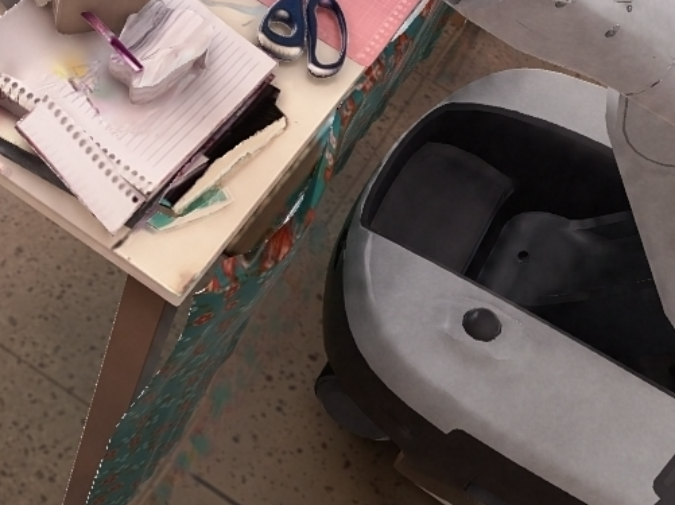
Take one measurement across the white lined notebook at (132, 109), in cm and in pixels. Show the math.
True span ≈ 22.9 cm
Edge pixels: (5, 13), (203, 163)
Span in the image = √((203 - 5)² + (163 - 13)²) = 248 px
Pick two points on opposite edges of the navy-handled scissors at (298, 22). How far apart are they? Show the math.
True span ≈ 8.5 cm
Edge pixels: (270, 8), (347, 47)
Span in the image = √((347 - 270)² + (47 - 8)²) = 86 px
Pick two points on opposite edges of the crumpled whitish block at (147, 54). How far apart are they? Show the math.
True span ≈ 10.0 cm
Edge pixels: (115, 78), (203, 16)
Span in the image = √((203 - 115)² + (78 - 16)²) = 108 px
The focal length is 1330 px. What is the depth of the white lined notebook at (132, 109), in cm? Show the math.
Depth = focal length × true span / span in the image = 1330 × 22.9 / 248 = 122.8 cm
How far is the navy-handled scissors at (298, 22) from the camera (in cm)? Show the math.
Depth = focal length × true span / span in the image = 1330 × 8.5 / 86 = 131.5 cm
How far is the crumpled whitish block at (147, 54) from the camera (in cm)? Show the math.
Depth = focal length × true span / span in the image = 1330 × 10.0 / 108 = 123.1 cm
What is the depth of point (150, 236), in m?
1.17
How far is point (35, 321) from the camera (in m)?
1.94
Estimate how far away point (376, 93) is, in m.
1.36
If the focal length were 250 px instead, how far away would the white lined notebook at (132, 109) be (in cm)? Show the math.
Depth = focal length × true span / span in the image = 250 × 22.9 / 248 = 23.1 cm
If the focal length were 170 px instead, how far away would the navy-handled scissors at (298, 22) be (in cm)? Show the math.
Depth = focal length × true span / span in the image = 170 × 8.5 / 86 = 16.8 cm
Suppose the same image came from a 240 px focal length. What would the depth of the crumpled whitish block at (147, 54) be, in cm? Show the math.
Depth = focal length × true span / span in the image = 240 × 10.0 / 108 = 22.2 cm
